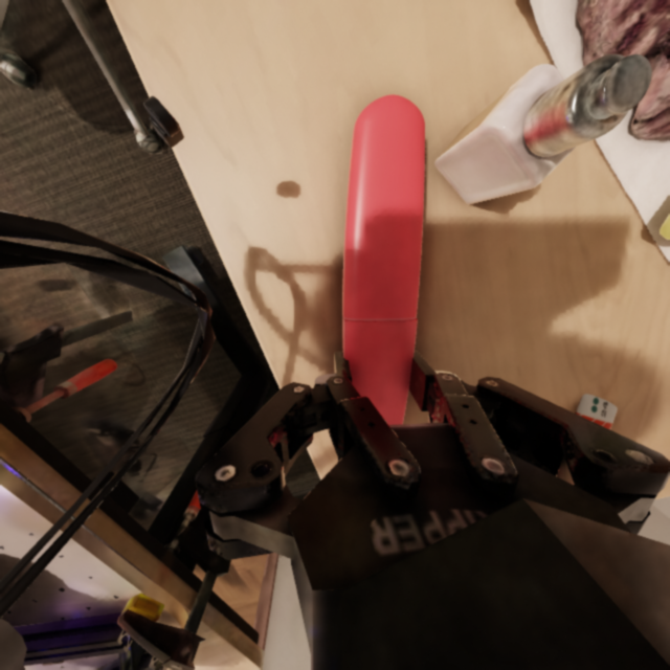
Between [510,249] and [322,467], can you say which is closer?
[510,249]

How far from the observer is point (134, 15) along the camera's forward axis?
11.5 centimetres

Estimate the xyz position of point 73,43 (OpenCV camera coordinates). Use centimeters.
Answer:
(-69.4, -77.4, 68.4)

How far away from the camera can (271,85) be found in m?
0.12

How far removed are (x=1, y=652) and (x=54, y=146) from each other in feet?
3.68

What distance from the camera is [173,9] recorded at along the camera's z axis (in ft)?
0.38

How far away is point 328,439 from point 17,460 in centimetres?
30.9

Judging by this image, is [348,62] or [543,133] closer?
[543,133]

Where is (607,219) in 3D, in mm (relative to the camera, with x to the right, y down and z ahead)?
(160, -68, 151)

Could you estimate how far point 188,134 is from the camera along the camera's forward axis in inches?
5.15

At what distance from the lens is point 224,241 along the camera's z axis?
0.487 feet

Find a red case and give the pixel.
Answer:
[389, 243]

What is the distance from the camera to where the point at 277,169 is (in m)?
0.14

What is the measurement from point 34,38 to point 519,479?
1.32m

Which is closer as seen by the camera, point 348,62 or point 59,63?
point 348,62

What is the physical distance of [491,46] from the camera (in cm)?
12.3

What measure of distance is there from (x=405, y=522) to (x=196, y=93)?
194 millimetres

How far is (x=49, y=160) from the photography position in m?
0.77
